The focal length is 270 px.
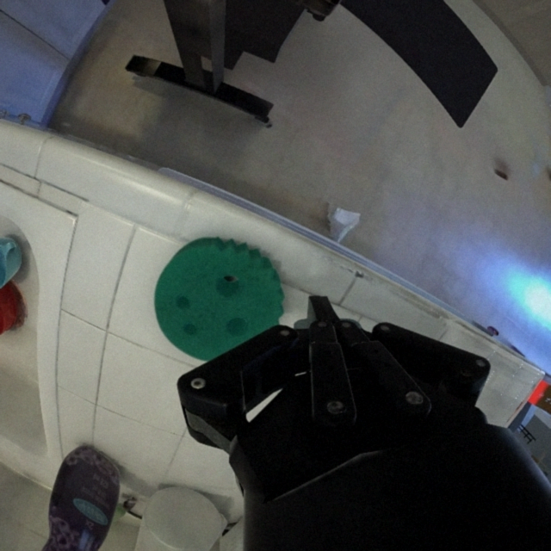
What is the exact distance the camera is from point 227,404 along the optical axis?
7.5cm

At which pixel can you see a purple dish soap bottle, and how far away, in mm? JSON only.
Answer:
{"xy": [89, 475], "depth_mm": 225}

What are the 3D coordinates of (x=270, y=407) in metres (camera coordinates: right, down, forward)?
(-0.001, 0.041, 0.078)

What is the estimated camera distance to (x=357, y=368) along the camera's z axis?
98mm

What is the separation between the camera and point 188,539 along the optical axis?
22.7 centimetres

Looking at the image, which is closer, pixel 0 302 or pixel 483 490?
pixel 483 490

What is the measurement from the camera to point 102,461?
261mm

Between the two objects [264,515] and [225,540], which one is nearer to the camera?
[264,515]

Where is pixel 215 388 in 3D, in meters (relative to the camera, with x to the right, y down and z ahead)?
(-0.019, 0.036, 0.080)

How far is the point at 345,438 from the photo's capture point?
6.4cm

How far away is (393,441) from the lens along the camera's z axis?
61mm

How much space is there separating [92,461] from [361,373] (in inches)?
14.93

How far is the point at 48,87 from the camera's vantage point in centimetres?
64.4

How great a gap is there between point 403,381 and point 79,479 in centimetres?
38.1

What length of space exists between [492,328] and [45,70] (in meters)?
1.66

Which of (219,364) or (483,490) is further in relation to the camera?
(219,364)

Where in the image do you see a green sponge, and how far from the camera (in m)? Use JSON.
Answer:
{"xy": [207, 312], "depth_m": 0.193}

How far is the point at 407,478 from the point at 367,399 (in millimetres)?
51

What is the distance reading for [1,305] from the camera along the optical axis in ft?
1.07
